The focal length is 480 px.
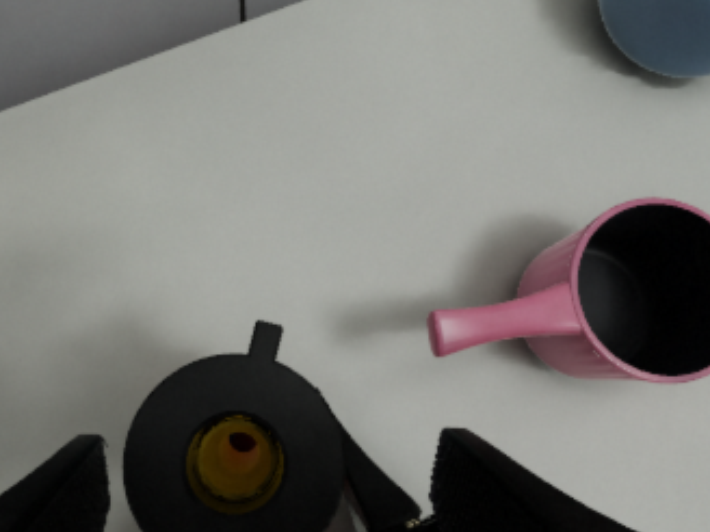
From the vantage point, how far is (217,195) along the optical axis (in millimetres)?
276

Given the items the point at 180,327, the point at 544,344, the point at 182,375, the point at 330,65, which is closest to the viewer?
the point at 182,375

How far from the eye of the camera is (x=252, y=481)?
5.93 inches

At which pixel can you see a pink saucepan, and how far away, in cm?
(650, 280), 30.7 cm

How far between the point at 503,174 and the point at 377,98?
0.284ft

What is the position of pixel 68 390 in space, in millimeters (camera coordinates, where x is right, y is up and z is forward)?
(-157, -67, 228)

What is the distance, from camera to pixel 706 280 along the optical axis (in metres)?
0.278

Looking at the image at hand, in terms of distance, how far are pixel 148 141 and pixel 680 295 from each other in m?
0.304

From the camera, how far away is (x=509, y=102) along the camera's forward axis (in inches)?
12.98

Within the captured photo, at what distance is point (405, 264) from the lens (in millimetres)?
288

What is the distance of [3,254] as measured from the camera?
0.789 feet

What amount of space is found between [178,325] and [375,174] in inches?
5.67

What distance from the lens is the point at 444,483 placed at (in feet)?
0.369

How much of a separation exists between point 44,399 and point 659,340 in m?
0.337

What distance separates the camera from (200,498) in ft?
0.424

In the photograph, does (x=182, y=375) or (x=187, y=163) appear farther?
(x=187, y=163)

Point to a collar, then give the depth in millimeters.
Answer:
[172, 407], 132 millimeters

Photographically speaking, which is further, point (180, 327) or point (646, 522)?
point (646, 522)

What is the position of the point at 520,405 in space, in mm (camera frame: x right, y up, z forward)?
(88, -81, 279)
